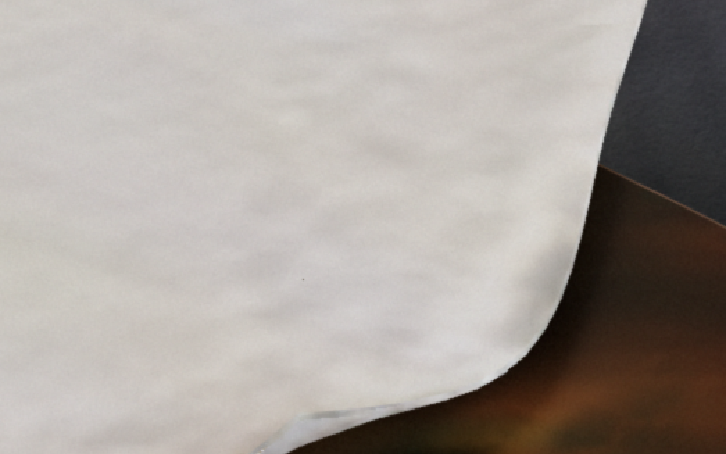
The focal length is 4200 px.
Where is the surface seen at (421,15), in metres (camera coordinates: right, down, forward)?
(0.005, -0.018, 0.365)

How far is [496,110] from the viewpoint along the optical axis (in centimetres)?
35.0

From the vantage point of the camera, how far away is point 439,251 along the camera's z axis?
33.5 centimetres

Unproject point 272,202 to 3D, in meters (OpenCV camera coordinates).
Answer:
(-0.007, -0.002, 0.342)

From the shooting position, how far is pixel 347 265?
334 mm

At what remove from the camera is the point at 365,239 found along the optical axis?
337 mm

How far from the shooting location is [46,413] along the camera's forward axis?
32.3cm

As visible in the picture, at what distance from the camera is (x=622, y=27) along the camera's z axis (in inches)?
14.10

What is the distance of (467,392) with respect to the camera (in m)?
0.319

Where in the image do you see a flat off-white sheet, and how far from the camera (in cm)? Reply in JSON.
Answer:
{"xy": [129, 124], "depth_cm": 35.3}

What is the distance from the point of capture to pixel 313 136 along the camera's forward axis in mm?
349
